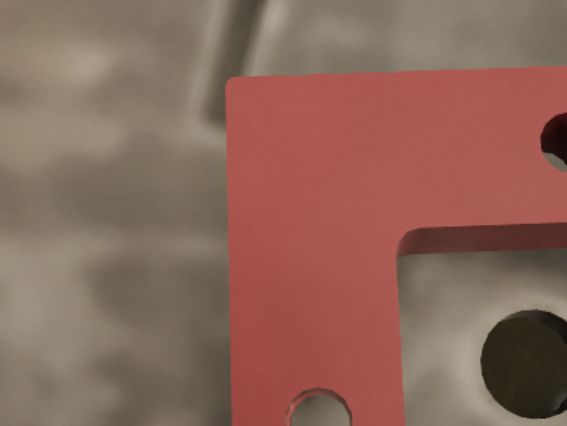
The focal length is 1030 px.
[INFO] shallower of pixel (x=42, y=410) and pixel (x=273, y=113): pixel (x=273, y=113)
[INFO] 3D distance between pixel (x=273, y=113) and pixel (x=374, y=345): 2.5 cm
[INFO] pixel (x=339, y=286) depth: 9.7 cm
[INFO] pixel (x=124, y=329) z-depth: 15.2 cm
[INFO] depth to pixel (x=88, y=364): 15.1 cm
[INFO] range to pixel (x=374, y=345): 9.6 cm
